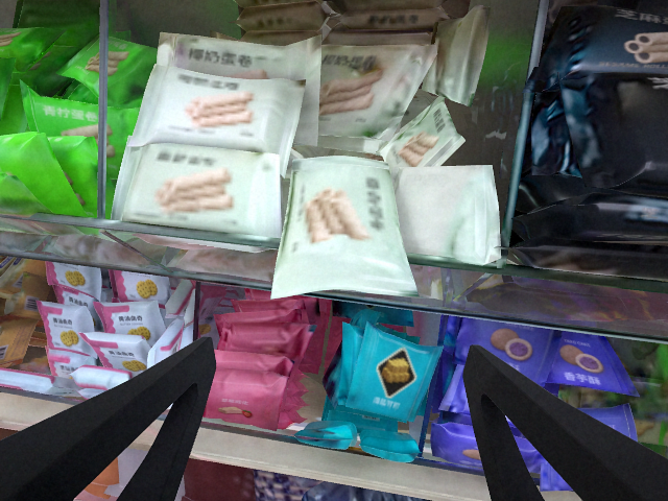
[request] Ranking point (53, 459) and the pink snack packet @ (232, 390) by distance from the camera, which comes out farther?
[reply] The pink snack packet @ (232, 390)
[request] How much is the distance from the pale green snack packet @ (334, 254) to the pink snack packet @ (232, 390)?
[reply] ~18.8 centimeters
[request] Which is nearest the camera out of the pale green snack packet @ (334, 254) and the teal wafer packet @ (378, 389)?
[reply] The pale green snack packet
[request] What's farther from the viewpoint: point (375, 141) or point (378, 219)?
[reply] Point (375, 141)
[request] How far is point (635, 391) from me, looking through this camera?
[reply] ~27.8 centimeters
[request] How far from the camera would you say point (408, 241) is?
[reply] ~17.4 centimeters
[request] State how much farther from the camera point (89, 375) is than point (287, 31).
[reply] ~4.9 centimeters
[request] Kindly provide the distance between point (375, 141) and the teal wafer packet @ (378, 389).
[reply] ~18.3 centimeters
